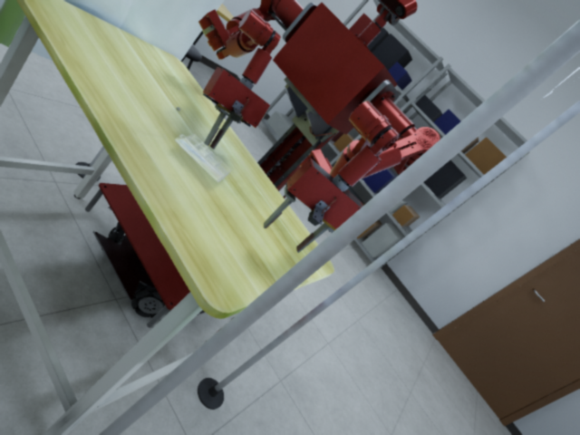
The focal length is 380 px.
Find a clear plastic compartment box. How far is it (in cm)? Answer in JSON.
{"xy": [194, 145], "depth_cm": 101.0}
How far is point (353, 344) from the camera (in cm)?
256.5
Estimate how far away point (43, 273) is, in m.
1.314
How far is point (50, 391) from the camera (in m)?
1.087
